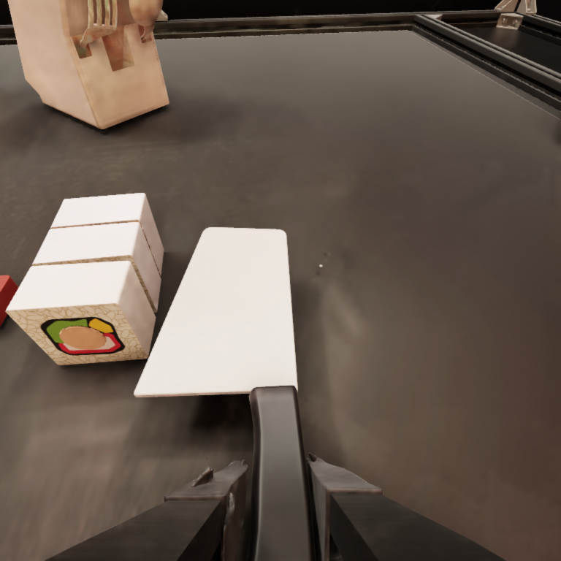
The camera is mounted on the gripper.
(1) The toy spoon near column 140, row 13 or the cleaver near column 212, row 336, which one's closer?
Solution: the cleaver
(2) From where this photo was taken, how far away is the toy fork near column 102, row 30, in cm?
Solution: 23 centimetres
(3) Depth to the sushi slice near column 64, row 319, please. Use cm.
Solution: 12 centimetres
(4) For this image, determine the depth of the surface at column 337, row 430. Use cm.
Solution: 12 centimetres
(5) Is the surface at column 242, row 404 at less than 9.6 centimetres from the camera? Return a boolean.
Solution: false
(6) Which is nearest the camera out of the surface at column 290, row 481 and the surface at column 321, row 153?
Solution: the surface at column 290, row 481
(7) I need to know which of the surface at column 534, row 174 and the surface at column 65, row 411 is farther from the camera.
Solution: the surface at column 534, row 174
(8) In three-dimensional space, how far apart are the cleaver near column 212, row 336 and the toy spoon near column 140, row 13, in cm?
Solution: 25 centimetres
